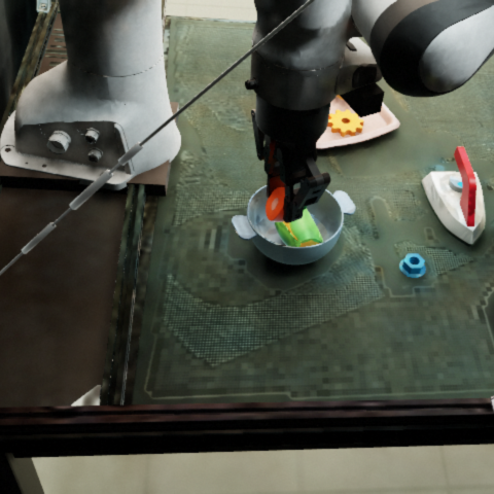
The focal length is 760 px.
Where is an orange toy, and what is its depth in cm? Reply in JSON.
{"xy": [277, 214], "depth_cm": 85.2}
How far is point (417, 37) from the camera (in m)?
0.611
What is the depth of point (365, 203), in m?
1.006
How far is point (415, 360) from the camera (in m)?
0.844
